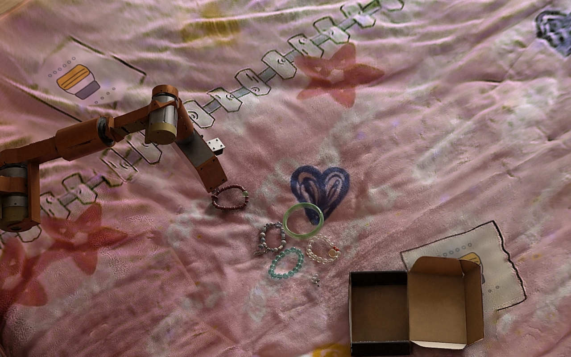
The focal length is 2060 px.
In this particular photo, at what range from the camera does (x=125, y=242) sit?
384.4 cm

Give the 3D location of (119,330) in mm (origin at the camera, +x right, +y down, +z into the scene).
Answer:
(-301, 276, 3729)

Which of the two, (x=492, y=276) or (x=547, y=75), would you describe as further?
(x=547, y=75)

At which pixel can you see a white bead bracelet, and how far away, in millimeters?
(334, 255), 3736 millimeters

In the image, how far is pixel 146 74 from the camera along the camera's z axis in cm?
407.6

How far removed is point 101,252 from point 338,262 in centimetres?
45.4

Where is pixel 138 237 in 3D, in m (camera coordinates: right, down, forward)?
(-0.276, 0.110, 3.844)

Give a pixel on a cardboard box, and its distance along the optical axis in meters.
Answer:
(453,315), 3.587 meters

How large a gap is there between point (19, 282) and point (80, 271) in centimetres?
11.7

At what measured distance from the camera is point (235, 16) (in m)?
4.108

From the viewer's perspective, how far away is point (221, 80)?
4033mm

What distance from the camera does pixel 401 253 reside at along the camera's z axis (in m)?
3.693

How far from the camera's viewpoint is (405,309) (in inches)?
143.00

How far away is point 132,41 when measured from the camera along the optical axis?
4.129 meters

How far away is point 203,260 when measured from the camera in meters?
3.778

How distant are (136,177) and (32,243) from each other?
9.20 inches

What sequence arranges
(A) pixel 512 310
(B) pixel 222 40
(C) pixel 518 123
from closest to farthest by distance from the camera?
(A) pixel 512 310, (C) pixel 518 123, (B) pixel 222 40

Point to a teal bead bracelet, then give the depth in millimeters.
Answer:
(298, 253), 3756 millimeters

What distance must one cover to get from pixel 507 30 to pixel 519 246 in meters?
0.505

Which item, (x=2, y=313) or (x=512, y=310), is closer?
(x=512, y=310)

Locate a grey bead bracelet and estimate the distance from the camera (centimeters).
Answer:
[278,226], 380.1 centimeters

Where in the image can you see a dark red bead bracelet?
[217, 207]
